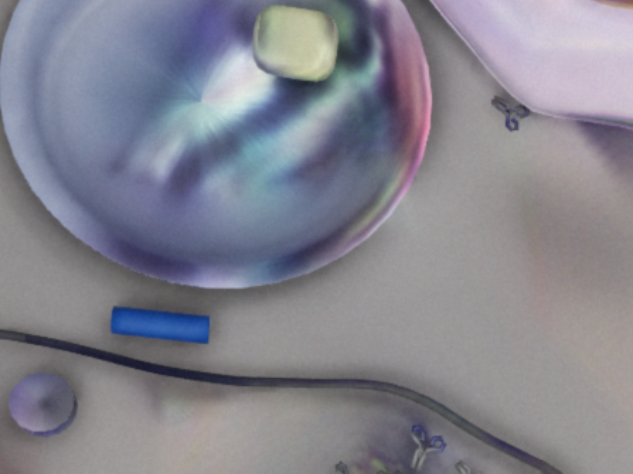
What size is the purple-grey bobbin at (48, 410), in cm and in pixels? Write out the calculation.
True size ≈ 2.5 cm
Edges: (19, 381), (67, 428)
Apparent size = √((67 − 19)² + (428 − 381)²) = 67 px
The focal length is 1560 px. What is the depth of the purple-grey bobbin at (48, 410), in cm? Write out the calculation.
Depth = focal length × true size ÷ apparent size = 1560 × 2.5 ÷ 67 = 58.2 cm
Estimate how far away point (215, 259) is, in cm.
57.8
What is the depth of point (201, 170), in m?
0.60
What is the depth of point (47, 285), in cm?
59.6
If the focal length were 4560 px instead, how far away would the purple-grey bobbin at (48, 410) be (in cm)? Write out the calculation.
Depth = focal length × true size ÷ apparent size = 4560 × 2.5 ÷ 67 = 170.1 cm
